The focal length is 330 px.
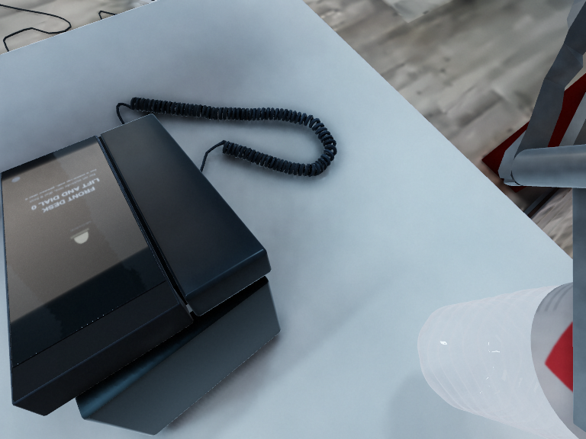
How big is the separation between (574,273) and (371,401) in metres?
0.186

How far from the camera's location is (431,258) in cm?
28.9

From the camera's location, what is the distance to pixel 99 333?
14.5 centimetres

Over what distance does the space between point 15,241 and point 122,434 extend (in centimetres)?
13.8

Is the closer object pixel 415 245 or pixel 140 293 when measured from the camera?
pixel 140 293

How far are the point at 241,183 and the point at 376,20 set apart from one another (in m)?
1.628

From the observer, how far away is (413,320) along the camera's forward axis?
0.266m

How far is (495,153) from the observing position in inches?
49.26

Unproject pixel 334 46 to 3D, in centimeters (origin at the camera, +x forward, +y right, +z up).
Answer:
(37.5, 4.8, 19.8)

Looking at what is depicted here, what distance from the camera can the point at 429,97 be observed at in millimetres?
1412

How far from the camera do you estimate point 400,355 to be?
0.254 metres

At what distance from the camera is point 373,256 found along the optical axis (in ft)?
0.928

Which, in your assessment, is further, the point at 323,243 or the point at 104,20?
the point at 104,20

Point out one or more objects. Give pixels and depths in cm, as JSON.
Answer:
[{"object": "black telephone", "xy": [216, 267], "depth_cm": 16.2}, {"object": "black coiled phone cord", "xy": [281, 164], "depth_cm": 29.4}]

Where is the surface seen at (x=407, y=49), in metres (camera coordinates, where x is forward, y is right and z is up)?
(1.511, 0.525, 0.782)

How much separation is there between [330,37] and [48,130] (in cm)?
30.4

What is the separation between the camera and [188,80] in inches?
12.96

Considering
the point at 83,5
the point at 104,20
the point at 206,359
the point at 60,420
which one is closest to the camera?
the point at 206,359
